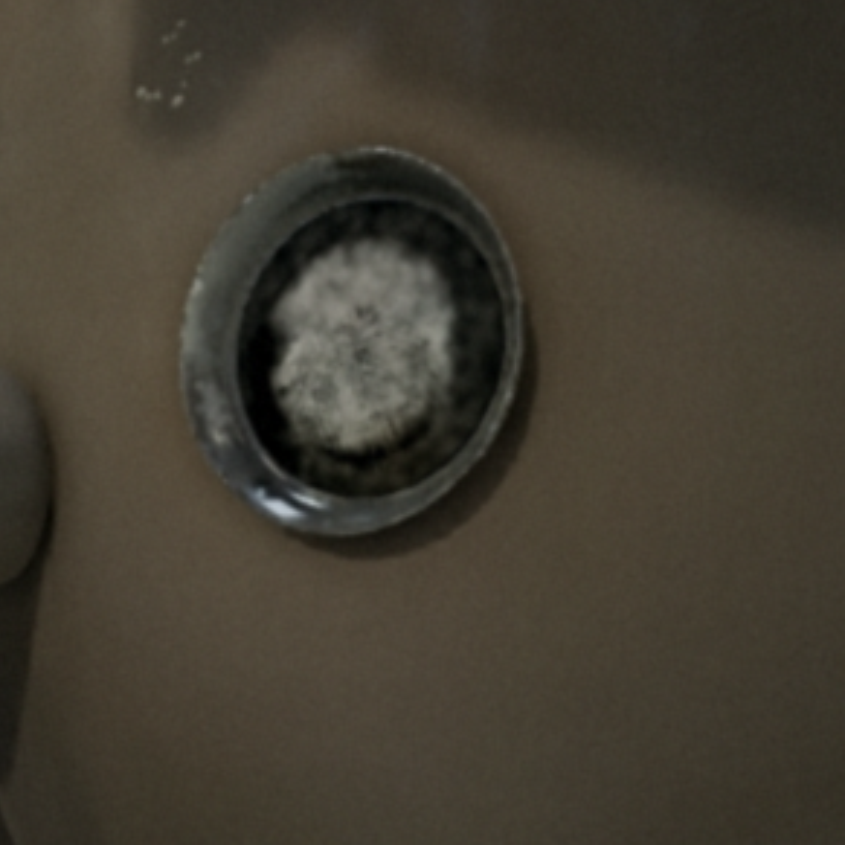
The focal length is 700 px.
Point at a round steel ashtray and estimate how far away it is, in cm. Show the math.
Position in the image: (323, 303)
Opposite edges: (351, 148), (351, 534)
Size in pixels = 534 − 148 = 386 px
True size ≈ 9.7 cm
Depth = focal length × true size / size in pixels = 700 × 9.7 / 386 = 17.6 cm
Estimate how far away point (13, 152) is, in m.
0.277
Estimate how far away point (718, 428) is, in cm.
13.8
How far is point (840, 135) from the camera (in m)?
0.126
